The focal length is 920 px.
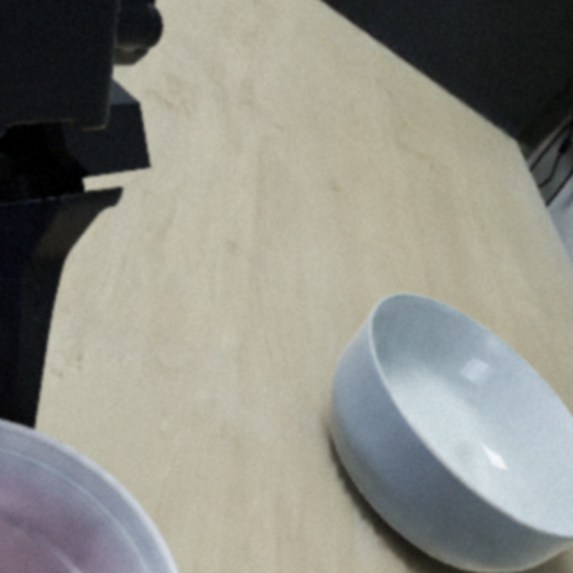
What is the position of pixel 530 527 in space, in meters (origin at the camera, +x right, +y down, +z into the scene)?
(0.124, 0.122, 0.461)

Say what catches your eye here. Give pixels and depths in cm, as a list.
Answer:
- bowl (502, 473): 59.6 cm

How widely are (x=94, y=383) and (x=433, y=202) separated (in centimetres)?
56.4

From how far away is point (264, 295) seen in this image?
607 millimetres

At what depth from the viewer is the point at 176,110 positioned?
730mm

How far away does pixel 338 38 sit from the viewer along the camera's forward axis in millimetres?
1168

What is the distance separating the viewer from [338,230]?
0.750m

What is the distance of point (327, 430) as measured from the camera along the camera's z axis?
540 mm

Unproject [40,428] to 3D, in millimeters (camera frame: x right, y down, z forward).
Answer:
(-108, 62, 411)

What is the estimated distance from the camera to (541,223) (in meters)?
1.127

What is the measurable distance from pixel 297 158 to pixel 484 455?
0.324 meters

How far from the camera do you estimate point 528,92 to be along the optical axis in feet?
5.274

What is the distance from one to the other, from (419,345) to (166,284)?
173 millimetres

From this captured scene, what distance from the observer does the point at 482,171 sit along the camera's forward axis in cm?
113.3
